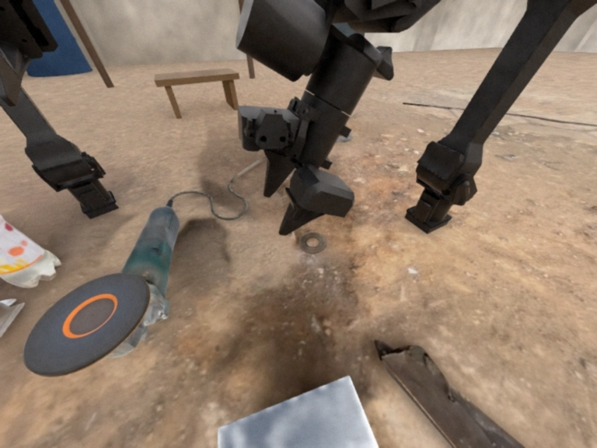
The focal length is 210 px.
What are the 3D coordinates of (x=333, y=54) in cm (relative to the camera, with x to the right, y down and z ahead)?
(3.2, -15.3, 18.9)

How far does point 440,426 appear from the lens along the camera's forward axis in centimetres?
21.6

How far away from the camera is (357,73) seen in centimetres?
19.3

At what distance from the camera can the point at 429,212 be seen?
1.332 feet

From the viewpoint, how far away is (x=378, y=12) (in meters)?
0.160

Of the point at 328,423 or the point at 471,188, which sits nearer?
the point at 328,423

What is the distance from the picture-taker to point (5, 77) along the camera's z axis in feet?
0.507

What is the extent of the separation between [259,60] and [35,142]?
0.495m

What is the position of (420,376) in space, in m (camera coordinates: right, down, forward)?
(0.144, 0.179, 0.245)

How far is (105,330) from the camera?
21.1 centimetres

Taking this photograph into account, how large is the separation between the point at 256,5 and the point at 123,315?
0.304 m

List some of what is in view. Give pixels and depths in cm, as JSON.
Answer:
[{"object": "low wooden bench", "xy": [177, 78], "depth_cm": 95.3}, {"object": "green angle grinder", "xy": [65, 340], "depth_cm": 20.5}, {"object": "small grey disc", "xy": [304, 237], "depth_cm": 43.1}, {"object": "dark brown crumpled strip", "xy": [451, 411], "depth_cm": 22.5}]

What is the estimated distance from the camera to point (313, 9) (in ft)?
0.527

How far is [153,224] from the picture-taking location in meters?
0.386

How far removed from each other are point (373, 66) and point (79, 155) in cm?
55.1

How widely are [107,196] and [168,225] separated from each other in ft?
0.796
